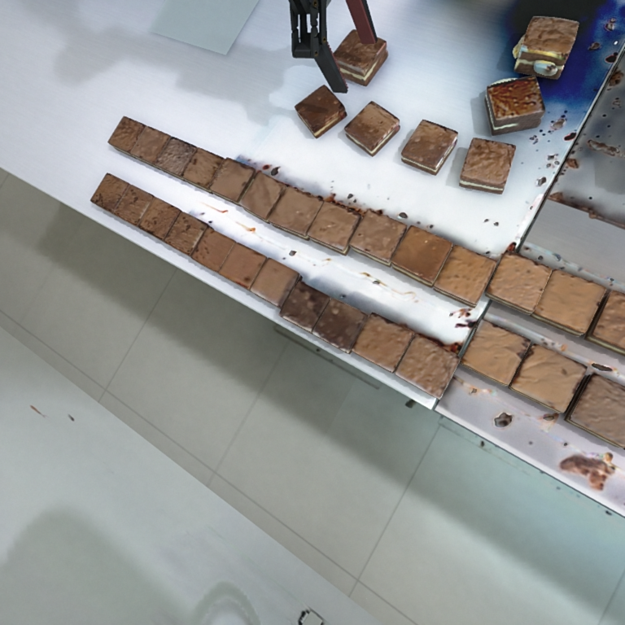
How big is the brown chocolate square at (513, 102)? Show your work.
Physical size ≈ 7.1 cm
Opposite edges: (509, 78), (519, 130)
Apparent size = √((519 - 509)² + (130 - 78)²) = 53 px
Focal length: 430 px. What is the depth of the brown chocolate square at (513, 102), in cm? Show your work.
Distance from the camera = focal length × physical size / apparent size = 430 × 7.1 / 53 = 57.6 cm
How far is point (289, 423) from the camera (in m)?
1.438
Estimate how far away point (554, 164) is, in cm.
54.0
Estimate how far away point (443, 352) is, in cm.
50.6
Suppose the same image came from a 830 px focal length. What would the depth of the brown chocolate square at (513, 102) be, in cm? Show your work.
Distance from the camera = focal length × physical size / apparent size = 830 × 7.1 / 53 = 111.2 cm
